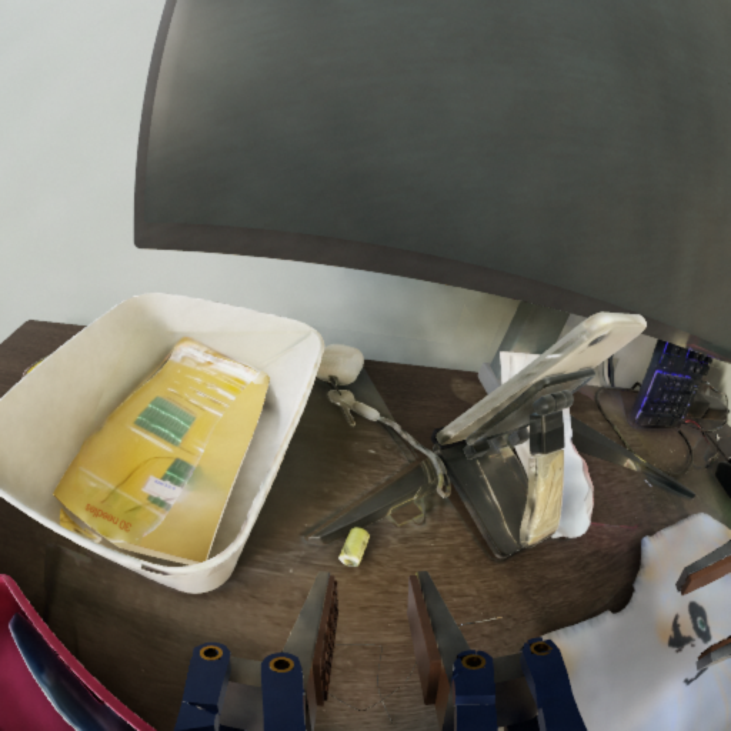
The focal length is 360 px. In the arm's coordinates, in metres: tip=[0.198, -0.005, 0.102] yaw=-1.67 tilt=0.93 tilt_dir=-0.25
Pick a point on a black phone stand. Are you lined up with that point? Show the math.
Black phone stand: pixel (493, 498)
Spot straight below the gripper: (347, 634)
Gap right in the picture ≈ 0.101 m
Gap up in the picture ≈ 0.094 m
Picture right, in the arm's axes = (cos(yaw), sin(yaw)) = (cos(-1.67), sin(-1.67)) = (-0.099, -0.995)
Picture up, in the arm's axes = (-sin(yaw), cos(yaw)) = (0.995, -0.099)
Move = gap right * picture right + gap up * picture up = 0.101 * (-0.099, -0.995) + 0.094 * (0.995, -0.099) = (0.084, -0.110) m
Target = tip + move = (0.198, -0.005) + (0.084, -0.110) = (0.282, -0.115) m
Length of the move = sqrt(0.084^2 + (-0.110)^2) = 0.138 m
Lined up (within 0.02 m)? 0.138 >= 0.02, so no
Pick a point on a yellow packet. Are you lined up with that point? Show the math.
Yellow packet: pixel (186, 423)
Spot straight below the gripper: (347, 634)
Gap right in the picture ≈ -0.121 m
Gap up in the picture ≈ 0.113 m
Picture right, in the arm's axes = (cos(yaw), sin(yaw)) = (cos(-1.67), sin(-1.67)) = (-0.099, -0.995)
Picture up, in the arm's axes = (-sin(yaw), cos(yaw)) = (0.995, -0.099)
Move = gap right * picture right + gap up * picture up = -0.121 * (-0.099, -0.995) + 0.113 * (0.995, -0.099) = (0.124, 0.109) m
Target = tip + move = (0.198, -0.005) + (0.124, 0.109) = (0.322, 0.104) m
Length of the move = sqrt(0.124^2 + 0.109^2) = 0.165 m
Lined up (within 0.02 m)? 0.165 >= 0.02, so no
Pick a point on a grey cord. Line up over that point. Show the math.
Grey cord: pixel (359, 406)
Spot straight below the gripper: (347, 634)
Gap right in the picture ≈ 0.003 m
Gap up in the picture ≈ 0.192 m
Picture right, in the arm's axes = (cos(yaw), sin(yaw)) = (cos(-1.67), sin(-1.67)) = (-0.099, -0.995)
Picture up, in the arm's axes = (-sin(yaw), cos(yaw)) = (0.995, -0.099)
Move = gap right * picture right + gap up * picture up = 0.003 * (-0.099, -0.995) + 0.192 * (0.995, -0.099) = (0.191, -0.022) m
Target = tip + move = (0.198, -0.005) + (0.191, -0.022) = (0.389, -0.027) m
Length of the move = sqrt(0.191^2 + (-0.022)^2) = 0.192 m
Lined up to begin with (within 0.02 m)? 0.192 >= 0.02, so no
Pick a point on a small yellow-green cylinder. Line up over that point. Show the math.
Small yellow-green cylinder: pixel (349, 548)
Spot straight below the gripper: (347, 634)
Gap right in the picture ≈ -0.002 m
Gap up in the picture ≈ 0.050 m
Picture right, in the arm's axes = (cos(yaw), sin(yaw)) = (cos(-1.67), sin(-1.67)) = (-0.099, -0.995)
Picture up, in the arm's axes = (-sin(yaw), cos(yaw)) = (0.995, -0.099)
Move = gap right * picture right + gap up * picture up = -0.002 * (-0.099, -0.995) + 0.050 * (0.995, -0.099) = (0.050, -0.003) m
Target = tip + move = (0.198, -0.005) + (0.050, -0.003) = (0.248, -0.008) m
Length of the move = sqrt(0.050^2 + (-0.003)^2) = 0.050 m
Lined up to begin with (within 0.02 m)? 0.050 >= 0.02, so no
